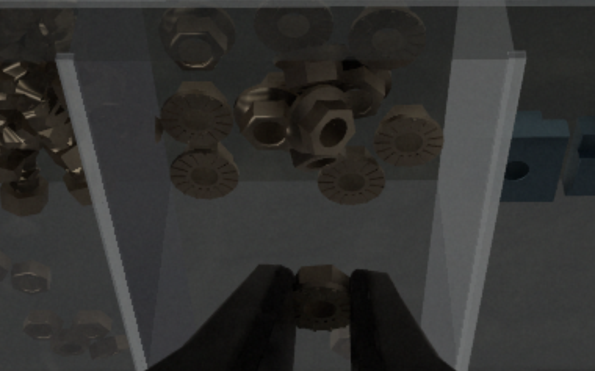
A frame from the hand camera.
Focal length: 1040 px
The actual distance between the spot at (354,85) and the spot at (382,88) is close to 5 mm.
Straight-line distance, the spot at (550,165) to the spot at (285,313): 59 mm.
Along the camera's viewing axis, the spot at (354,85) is 158 mm out.
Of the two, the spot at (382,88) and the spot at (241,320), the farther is the spot at (382,88).
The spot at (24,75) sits 151 mm from the camera.
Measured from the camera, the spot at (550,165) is 169 mm away.
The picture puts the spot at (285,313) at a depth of 133 mm.
